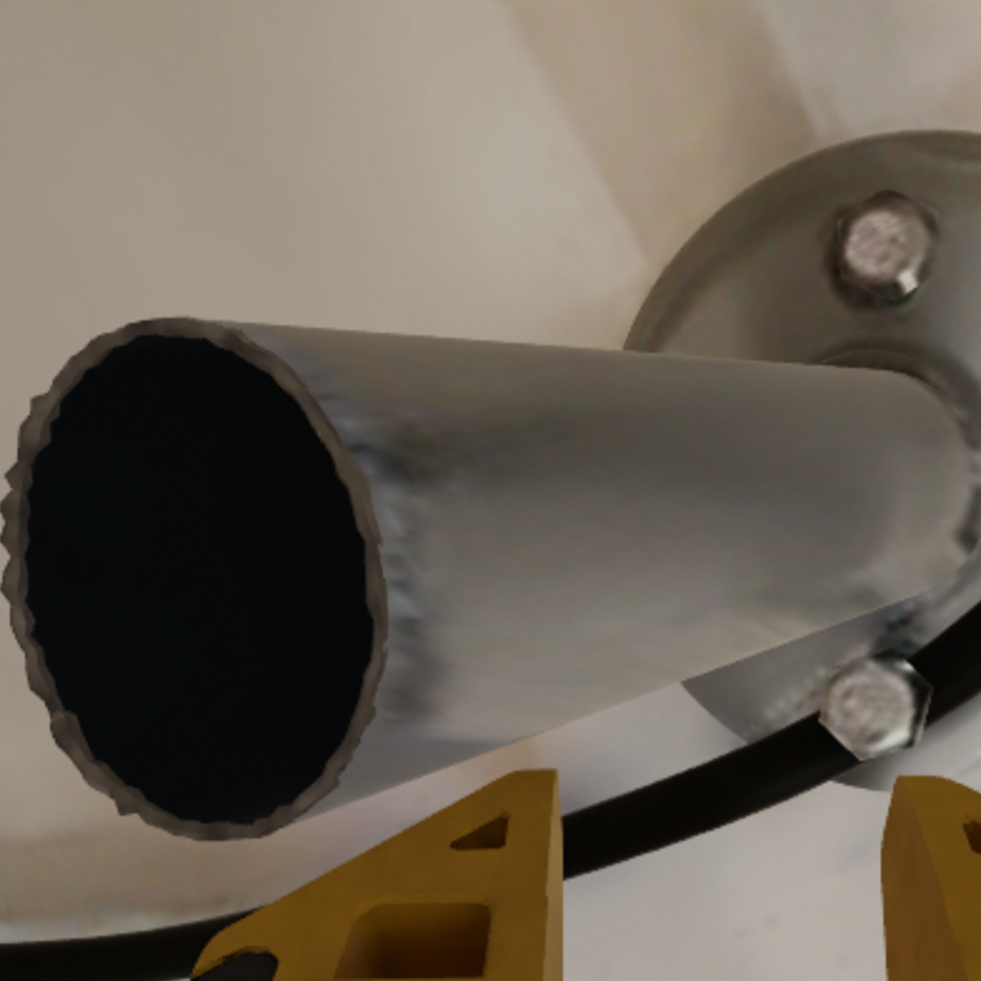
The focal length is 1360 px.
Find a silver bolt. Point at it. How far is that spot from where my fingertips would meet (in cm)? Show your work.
Where the fingertips would meet: pixel (723, 815), depth ≈ 13.1 cm
Silver bolt: pixel (874, 724), depth ≈ 14.0 cm
Ahead = object depth − fingertip depth = 14.0 − 13.1 = 0.9 cm
Right of the fingertips ≈ 1.6 cm
Down from the fingertips ≈ -0.8 cm
Distance = √(ahead² + right² + down²) = √(0.9² + 1.6² + (-0.8)²) = 2.0 cm
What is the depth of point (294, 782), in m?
0.07
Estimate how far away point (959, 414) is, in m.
0.14
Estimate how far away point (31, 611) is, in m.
0.07
